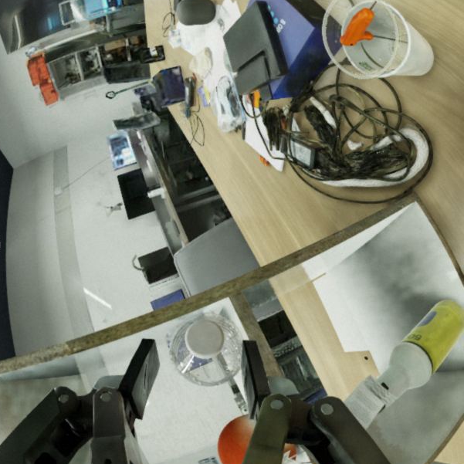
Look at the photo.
Which of the point at (380, 116) and the yellow bottle at pixel (439, 337) sits nearer to my fingertips? -> yellow bottle at pixel (439, 337)
Before grasping, in my camera's picture, do I need to go up or down to point straight at the point at (299, 77)? -> up
remaining fingertip advance to the tangled black cables at pixel (318, 156) in meters? -> 0.358
Check whether the tangled black cables at pixel (318, 156) lies right of the TCP. Yes or no? -> Yes
Is moving up or moving down in the wrist cam view what aims the gripper at the tangled black cables at pixel (318, 156)? -> up
Which direction and how far sideways to align the fingertips with the point at (365, 88) in meters? Positive means right. -> 0.240
